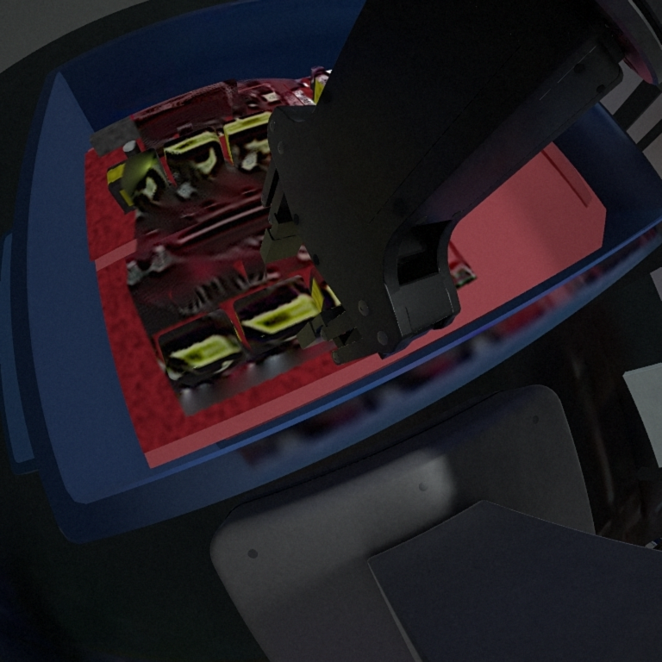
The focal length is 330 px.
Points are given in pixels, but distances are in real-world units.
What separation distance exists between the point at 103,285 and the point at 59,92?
0.639 feet

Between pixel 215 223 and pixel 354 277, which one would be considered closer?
pixel 354 277

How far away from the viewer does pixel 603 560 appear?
0.421 feet

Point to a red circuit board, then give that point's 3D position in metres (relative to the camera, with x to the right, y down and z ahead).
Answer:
(187, 131), at (-0.106, -0.147, 0.201)

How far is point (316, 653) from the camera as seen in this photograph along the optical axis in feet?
0.926

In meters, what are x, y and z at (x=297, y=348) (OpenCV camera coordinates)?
(-0.018, 0.010, 0.185)

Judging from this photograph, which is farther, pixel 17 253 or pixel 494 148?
pixel 17 253

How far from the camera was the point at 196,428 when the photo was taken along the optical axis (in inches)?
6.59

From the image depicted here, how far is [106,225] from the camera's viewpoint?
7.68 inches

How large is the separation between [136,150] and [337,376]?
0.217 metres

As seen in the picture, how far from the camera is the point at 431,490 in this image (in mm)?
355

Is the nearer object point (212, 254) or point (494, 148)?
point (494, 148)

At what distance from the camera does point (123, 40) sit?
6.92 inches

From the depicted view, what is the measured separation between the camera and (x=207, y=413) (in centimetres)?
17.0

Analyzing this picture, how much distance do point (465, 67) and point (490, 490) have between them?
44.2 cm

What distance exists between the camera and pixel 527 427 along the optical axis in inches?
15.18

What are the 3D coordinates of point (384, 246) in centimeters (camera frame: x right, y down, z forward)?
(1.2, -1.9, 7.4)

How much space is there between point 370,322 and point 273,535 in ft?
1.121
